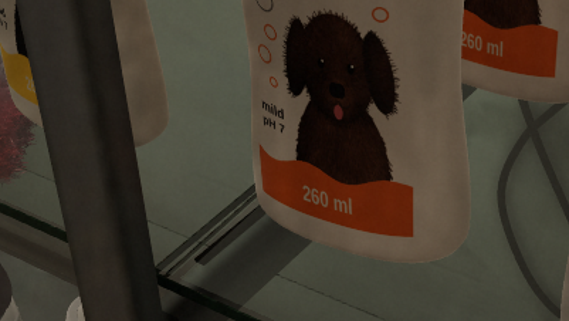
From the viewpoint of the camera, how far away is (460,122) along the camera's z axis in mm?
380

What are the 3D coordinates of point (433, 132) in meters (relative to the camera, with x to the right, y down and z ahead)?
(0.043, -0.008, 0.372)

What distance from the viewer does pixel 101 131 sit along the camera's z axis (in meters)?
0.346

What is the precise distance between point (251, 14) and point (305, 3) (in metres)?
0.025

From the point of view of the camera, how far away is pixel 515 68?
46.0 centimetres

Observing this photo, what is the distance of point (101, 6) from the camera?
329 millimetres

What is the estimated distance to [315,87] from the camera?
373 mm

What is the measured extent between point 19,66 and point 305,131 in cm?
13.5

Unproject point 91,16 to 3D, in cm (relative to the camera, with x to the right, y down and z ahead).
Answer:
(-5.0, -3.8, 32.7)

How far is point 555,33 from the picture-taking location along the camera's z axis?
0.447m

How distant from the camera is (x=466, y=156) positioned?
0.388 m

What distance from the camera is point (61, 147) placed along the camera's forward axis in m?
0.361

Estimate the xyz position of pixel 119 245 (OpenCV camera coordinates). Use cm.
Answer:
(-4.8, 2.5, 37.0)

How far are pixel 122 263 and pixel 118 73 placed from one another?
0.063 m

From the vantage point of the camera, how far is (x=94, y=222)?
37.2 centimetres

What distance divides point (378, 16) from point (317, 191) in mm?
70

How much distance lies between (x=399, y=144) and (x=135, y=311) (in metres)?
0.095
